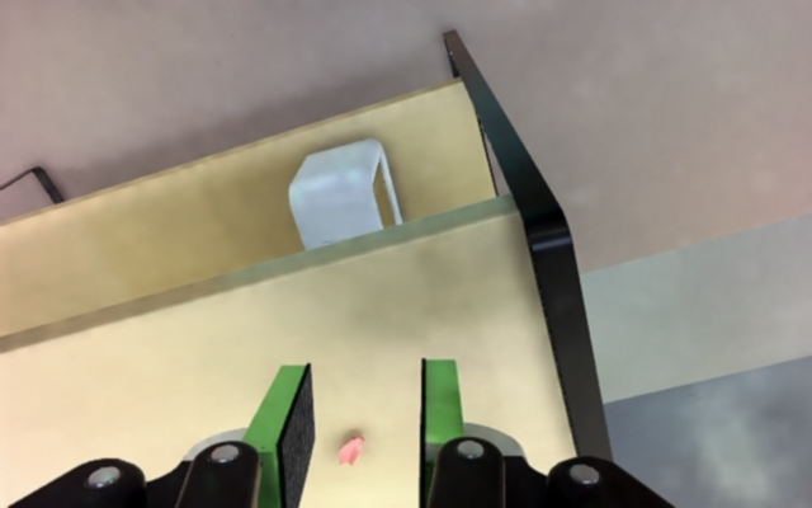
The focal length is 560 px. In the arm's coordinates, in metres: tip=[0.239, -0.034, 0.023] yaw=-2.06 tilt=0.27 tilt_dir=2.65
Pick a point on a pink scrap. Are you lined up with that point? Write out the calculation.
Pink scrap: pixel (352, 450)
Spot straight below the gripper: (374, 305)
Offset right in the picture ~ -0.010 m
Offset up in the picture ~ -0.064 m
Picture right, in the arm's axes = (cos(yaw), sin(yaw)) = (cos(-2.06), sin(-2.06)) = (-0.470, -0.883)
Picture up, in the arm's axes = (-sin(yaw), cos(yaw)) = (0.883, -0.470)
Move = offset right * picture right + offset up * picture up = -0.010 * (-0.470, -0.883) + (-0.064) * (0.883, -0.470) = (-0.052, 0.039) m
Target = tip + move = (0.239, -0.034) + (-0.052, 0.039) = (0.187, 0.005) m
Length of the move = sqrt((-0.052)**2 + 0.039**2) = 0.065 m
Lined up (within 0.02 m)? 0.065 >= 0.02, so no
